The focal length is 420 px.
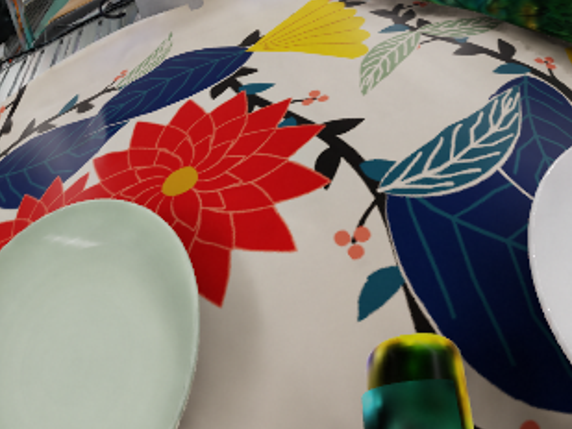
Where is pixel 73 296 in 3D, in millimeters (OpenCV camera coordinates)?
(-141, 53, 250)

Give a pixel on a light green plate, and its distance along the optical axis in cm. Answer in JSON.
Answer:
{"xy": [121, 309], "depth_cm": 23.4}

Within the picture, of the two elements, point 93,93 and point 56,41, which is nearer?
point 93,93

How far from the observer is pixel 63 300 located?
0.25m

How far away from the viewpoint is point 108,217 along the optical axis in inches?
10.33

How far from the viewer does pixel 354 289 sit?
0.21m

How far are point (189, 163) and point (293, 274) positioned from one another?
134 mm

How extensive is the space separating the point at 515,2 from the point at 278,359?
0.39 m

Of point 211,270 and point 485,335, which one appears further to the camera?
point 211,270

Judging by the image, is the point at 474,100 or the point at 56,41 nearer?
the point at 474,100

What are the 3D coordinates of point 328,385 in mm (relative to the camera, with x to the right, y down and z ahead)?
(16, 79, 184)

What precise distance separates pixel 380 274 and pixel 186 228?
129 millimetres

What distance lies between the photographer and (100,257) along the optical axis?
0.26 meters

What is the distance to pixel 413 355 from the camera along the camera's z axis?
0.387ft

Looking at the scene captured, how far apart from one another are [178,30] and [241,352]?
42.1cm

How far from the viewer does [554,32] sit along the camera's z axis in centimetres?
32.2

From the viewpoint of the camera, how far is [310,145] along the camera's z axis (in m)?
0.29

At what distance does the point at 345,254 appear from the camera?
230mm
